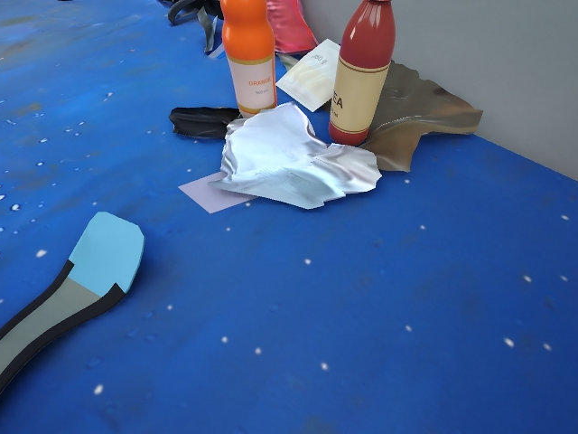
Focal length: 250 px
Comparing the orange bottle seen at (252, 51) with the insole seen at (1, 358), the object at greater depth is the orange bottle.
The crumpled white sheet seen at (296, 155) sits 37.0 cm from the camera.
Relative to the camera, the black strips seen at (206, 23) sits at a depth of 59.0 cm.
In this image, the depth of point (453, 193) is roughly 35.4 cm.
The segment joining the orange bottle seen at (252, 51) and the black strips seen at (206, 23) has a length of 38.7 cm.
